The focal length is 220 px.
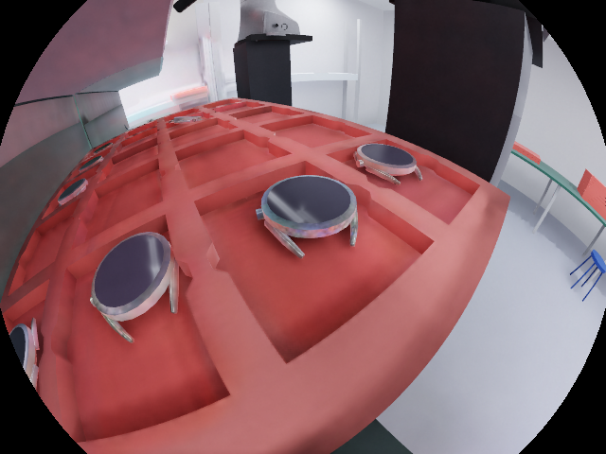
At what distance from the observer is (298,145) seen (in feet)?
0.51

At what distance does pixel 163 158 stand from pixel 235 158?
2.73 inches

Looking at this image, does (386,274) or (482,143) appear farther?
(482,143)

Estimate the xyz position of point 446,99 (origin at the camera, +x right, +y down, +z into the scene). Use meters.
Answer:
(0.140, -0.124, 0.152)

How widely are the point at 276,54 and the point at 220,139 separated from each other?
1.725 feet

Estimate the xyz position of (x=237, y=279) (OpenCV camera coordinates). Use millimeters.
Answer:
(-26, 20, 80)

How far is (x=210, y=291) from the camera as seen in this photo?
0.209 feet

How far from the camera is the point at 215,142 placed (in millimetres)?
189

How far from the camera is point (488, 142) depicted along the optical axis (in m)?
0.13

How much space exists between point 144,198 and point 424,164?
0.728ft

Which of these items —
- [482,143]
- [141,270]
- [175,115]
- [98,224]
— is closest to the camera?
[141,270]

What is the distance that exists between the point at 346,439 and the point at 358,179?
0.11m

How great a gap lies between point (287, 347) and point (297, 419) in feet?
0.08

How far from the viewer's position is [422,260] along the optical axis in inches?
2.81

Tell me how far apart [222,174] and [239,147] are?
0.06 m

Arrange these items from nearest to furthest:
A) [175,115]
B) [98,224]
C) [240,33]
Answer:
[98,224]
[175,115]
[240,33]

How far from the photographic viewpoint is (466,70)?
118 millimetres

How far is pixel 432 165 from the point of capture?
0.15m

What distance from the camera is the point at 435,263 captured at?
0.07 meters

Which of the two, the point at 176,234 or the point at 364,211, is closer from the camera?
the point at 176,234

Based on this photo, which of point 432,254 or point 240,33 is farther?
point 240,33

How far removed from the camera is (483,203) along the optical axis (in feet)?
0.33

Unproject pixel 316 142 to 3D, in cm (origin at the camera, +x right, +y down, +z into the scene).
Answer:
(1.3, -7.8, 18.9)
